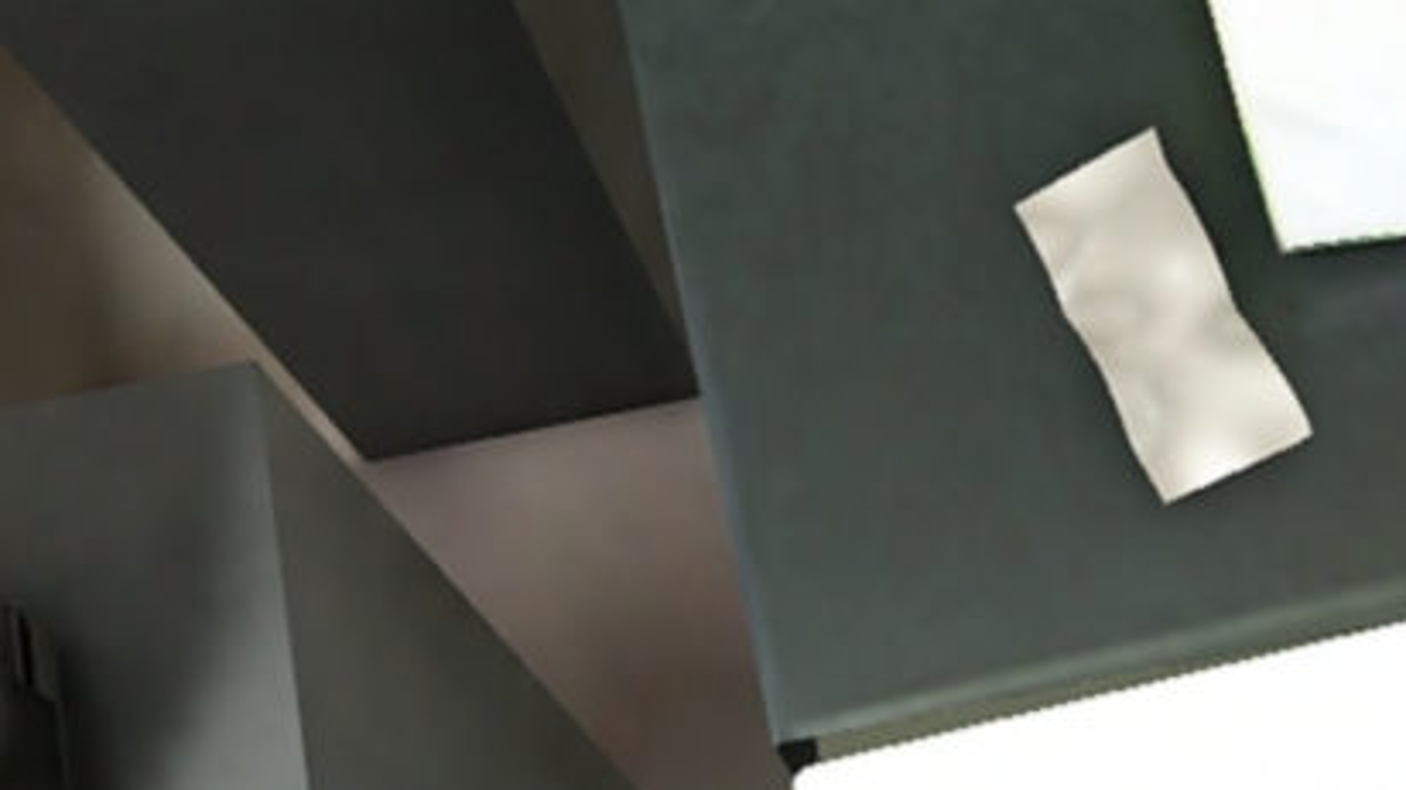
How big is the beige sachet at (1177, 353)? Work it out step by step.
True span ≈ 5.8 cm
Edges: (1078, 167), (1238, 468)
Span in the image = √((1238 - 1078)² + (468 - 167)²) = 341 px
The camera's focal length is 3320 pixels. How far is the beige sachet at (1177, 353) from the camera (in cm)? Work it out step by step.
Distance from the camera = focal length × true span / span in the image = 3320 × 5.8 / 341 = 56.5 cm
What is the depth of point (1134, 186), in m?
0.550
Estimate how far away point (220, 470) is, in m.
0.551
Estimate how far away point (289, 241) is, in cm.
111.3
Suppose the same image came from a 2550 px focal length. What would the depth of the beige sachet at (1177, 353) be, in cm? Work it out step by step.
Distance from the camera = focal length × true span / span in the image = 2550 × 5.8 / 341 = 43.4 cm
